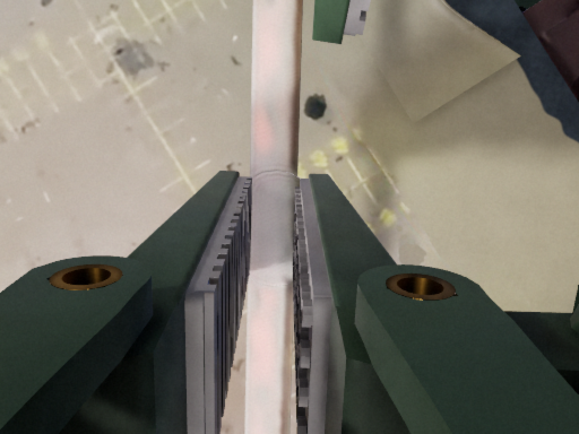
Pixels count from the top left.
Of the two, pixel (195, 165) and pixel (543, 332), the farther is pixel (195, 165).
The z-distance from the camera to pixel (390, 114) is 22.9cm.
The camera sees pixel (282, 136) at a depth of 12.2cm.
Between pixel (556, 149) and pixel (282, 132), the one that lies farther from the camera is pixel (556, 149).
The z-distance from the camera to pixel (52, 43) is 22.8cm.
